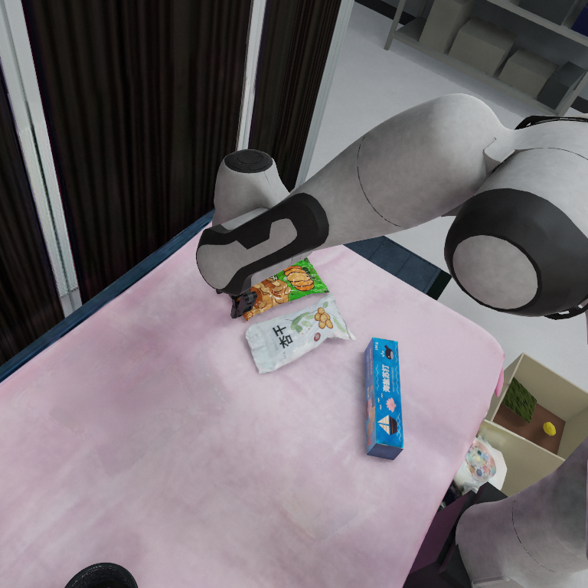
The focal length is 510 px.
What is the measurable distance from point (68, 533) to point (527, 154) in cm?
73.4

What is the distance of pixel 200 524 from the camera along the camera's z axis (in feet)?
2.448

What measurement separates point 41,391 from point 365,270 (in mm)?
675

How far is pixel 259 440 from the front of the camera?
0.841 metres

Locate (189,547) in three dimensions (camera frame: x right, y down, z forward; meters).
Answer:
(-0.149, 0.362, 0.724)

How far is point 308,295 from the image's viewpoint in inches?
41.36

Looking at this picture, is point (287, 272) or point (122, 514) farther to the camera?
point (287, 272)

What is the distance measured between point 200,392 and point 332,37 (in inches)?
46.08

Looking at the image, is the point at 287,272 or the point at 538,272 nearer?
the point at 538,272

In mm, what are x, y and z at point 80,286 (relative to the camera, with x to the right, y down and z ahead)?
(-581, -20, 1380)

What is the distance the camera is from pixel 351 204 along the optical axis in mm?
515

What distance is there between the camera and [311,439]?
33.85 inches

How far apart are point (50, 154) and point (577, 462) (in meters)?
1.060

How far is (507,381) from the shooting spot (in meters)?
1.529

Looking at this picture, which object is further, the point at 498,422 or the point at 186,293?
the point at 498,422

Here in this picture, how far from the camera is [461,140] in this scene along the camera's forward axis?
0.422 metres

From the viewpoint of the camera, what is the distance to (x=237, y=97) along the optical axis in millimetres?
1195
